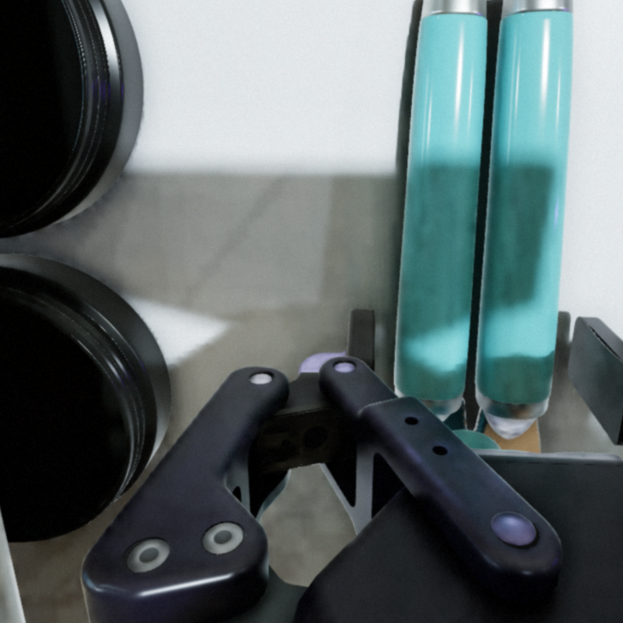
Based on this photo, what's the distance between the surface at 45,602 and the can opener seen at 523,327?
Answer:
About 22.9 cm.
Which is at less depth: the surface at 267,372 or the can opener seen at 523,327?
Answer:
The surface at 267,372.
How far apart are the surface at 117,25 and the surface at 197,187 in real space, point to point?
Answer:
About 4.9 cm.
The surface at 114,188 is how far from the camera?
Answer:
About 17.0 cm.
